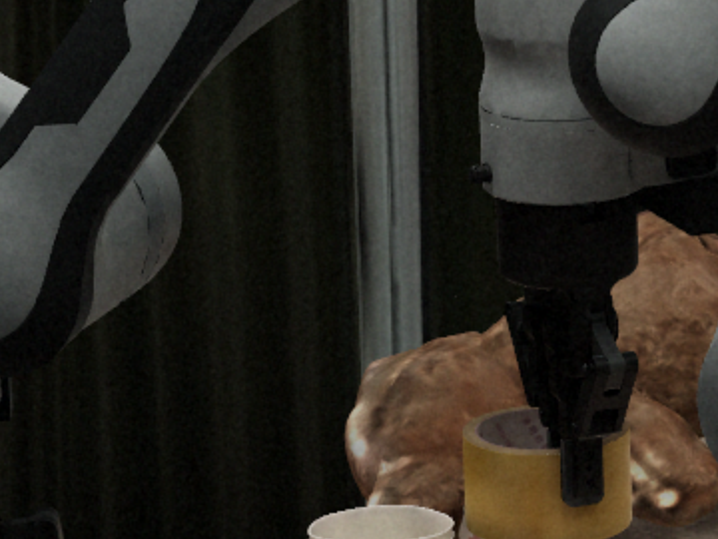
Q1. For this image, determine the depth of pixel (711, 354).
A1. 3.55 m.

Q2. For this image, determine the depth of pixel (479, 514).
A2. 4.25 m.

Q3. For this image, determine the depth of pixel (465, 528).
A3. 4.45 m.

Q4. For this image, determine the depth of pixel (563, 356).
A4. 4.19 m.

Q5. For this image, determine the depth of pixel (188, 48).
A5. 3.62 m.

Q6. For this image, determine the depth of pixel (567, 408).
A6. 4.20 m.

